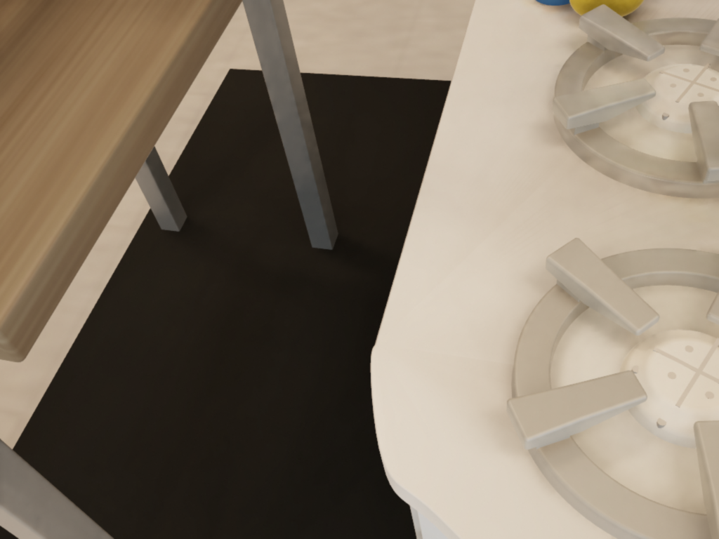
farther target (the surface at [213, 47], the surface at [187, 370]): surface at [187, 370]
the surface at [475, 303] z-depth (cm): 32
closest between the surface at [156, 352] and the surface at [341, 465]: surface at [341, 465]
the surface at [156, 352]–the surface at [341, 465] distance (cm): 29
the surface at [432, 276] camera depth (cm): 34
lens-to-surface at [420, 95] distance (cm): 118
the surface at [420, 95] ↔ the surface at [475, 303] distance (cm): 90
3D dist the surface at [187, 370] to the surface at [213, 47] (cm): 62
